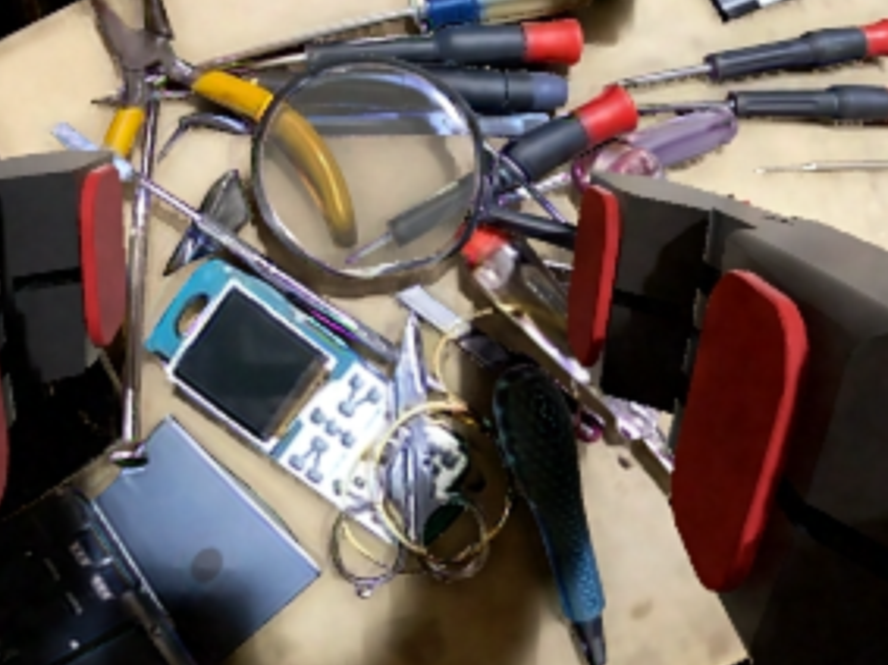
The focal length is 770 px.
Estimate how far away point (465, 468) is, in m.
0.229
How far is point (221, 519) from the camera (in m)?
0.231
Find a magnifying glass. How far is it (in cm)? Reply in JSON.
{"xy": [403, 161], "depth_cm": 20.0}
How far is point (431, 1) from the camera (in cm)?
20.0
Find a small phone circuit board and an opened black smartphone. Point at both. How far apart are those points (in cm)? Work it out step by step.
Small phone circuit board: at (268, 381), depth ≈ 21.7 cm
Opened black smartphone: at (20, 566), depth ≈ 21.1 cm
Gap in the image plane ≈ 9.2 cm
Depth gap = 21.7 − 21.1 = 0.6 cm
Straight-line distance = √(gap in the image plane² + depth gap²) = √(9.2² + 0.6²) = 9.2 cm
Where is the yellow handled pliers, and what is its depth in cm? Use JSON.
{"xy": [152, 48], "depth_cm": 20.4}
